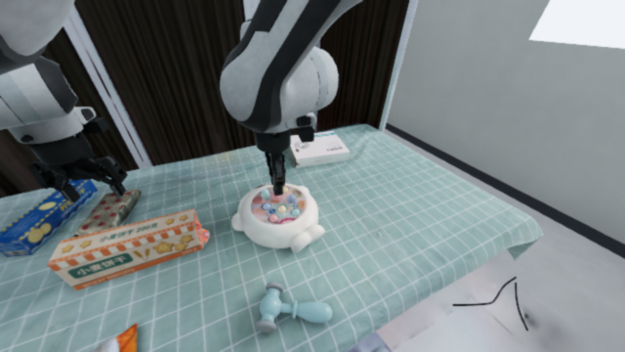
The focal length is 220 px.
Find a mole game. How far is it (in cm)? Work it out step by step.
Position in the image: (258, 209)
Opposite edges: (238, 208), (318, 222)
Size in pixels = sqrt((318 - 238)^2 + (222 - 208)^2) = 81 px
True size ≈ 20.6 cm
Distance from the camera = focal length * true size / size in pixels = 220 * 20.6 / 81 = 56.0 cm
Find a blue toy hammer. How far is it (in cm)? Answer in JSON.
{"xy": [272, 305], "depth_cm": 36.8}
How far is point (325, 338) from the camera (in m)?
0.359
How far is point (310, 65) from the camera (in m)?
0.289
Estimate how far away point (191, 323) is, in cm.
37.4
